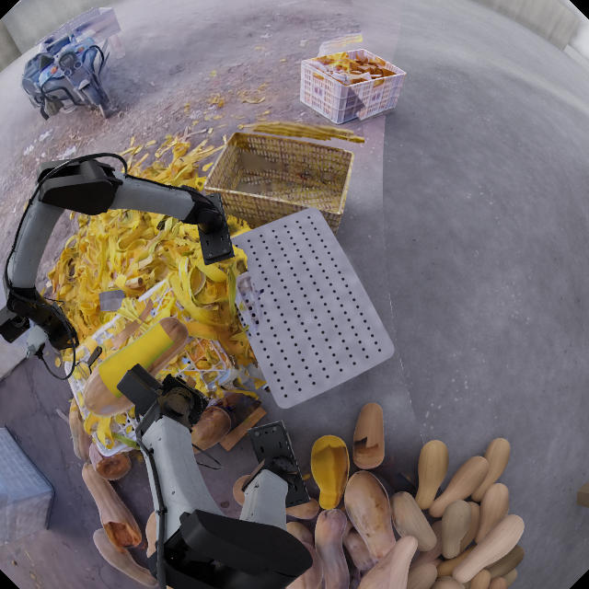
1. distance camera the spot at pixel 231,393
Answer in centimetres. Return JSON.
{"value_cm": 91}
2. Distance from the unpeeled squash seen at 364,504 to the white crate seen at 344,82 (centimetres)? Return JSON.
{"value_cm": 173}
3. Report the point-to-point distance between the perforated crate seen at 323,348 and the cut squash seen at 115,516. Answer in centimetres. Return JSON.
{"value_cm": 99}
4. Less than 60 centimeters between the lens and the white crate seen at 344,82? Return JSON.
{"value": false}
5. I'm trying to tell which is farther from the camera, the spot at pixel 121,220 or the cut squash seen at 115,516. Return JSON.
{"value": "spot at pixel 121,220"}
6. The unpeeled squash seen at 364,504 is how far from the camera (centimetres)? Return JSON.
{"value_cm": 65}
7. Of the perforated crate seen at 323,348 and the spot at pixel 81,215, which one is farther from the camera? Return JSON.
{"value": "spot at pixel 81,215"}
